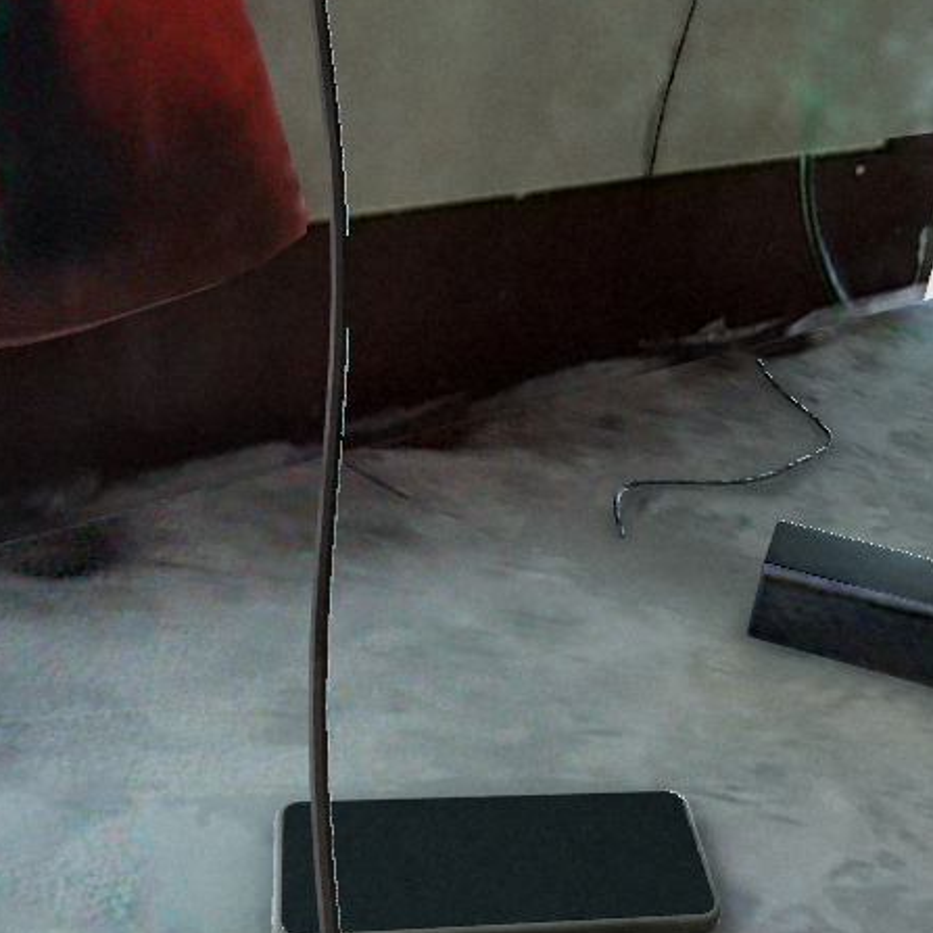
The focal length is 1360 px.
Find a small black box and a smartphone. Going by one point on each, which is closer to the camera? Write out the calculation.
Small black box: pixel (869, 625), depth ≈ 70.9 cm
Smartphone: pixel (627, 883), depth ≈ 55.2 cm
Compare the depths: 55.2 < 70.9
Closer: smartphone
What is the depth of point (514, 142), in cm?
85.0
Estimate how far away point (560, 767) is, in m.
0.62
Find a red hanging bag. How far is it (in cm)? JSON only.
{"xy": [61, 88], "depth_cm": 57.3}
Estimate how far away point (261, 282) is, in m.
0.77
